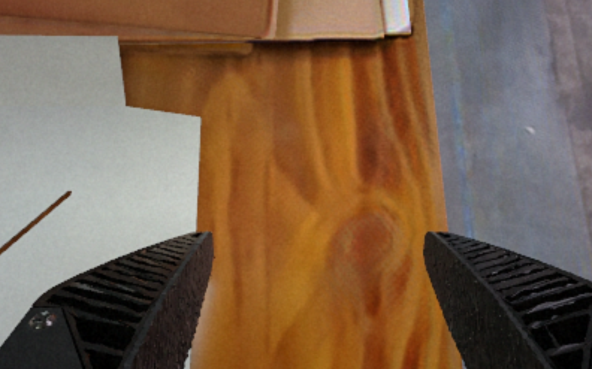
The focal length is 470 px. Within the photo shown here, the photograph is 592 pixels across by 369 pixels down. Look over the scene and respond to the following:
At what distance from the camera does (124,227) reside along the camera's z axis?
0.204m

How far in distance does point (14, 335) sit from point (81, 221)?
12.2 cm

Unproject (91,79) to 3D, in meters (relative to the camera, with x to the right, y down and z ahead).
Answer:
(-0.095, -0.049, 0.220)

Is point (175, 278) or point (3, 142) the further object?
point (3, 142)

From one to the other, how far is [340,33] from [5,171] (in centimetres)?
16.6

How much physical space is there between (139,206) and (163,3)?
9.1 cm

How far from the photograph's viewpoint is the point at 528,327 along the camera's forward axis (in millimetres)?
91

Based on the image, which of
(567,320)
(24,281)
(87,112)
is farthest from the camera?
(87,112)

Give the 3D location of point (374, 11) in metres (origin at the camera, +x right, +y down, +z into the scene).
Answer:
(0.039, -0.087, 0.236)

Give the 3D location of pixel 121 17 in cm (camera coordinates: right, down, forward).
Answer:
(-8.2, -7.8, 22.0)

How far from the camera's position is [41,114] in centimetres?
21.6

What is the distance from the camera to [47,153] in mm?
212

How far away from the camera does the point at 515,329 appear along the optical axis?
3.62 inches

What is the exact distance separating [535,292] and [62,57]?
21.7 cm

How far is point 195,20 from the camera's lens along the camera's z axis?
0.219 m

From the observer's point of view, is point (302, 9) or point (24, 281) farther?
point (302, 9)

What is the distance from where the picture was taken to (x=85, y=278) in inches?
4.26

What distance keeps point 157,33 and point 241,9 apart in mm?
45

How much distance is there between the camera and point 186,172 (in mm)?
212

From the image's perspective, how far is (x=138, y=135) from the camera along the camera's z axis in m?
0.216

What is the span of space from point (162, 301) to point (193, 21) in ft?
0.520

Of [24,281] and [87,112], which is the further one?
[87,112]

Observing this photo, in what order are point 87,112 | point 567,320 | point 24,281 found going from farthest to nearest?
point 87,112 → point 24,281 → point 567,320
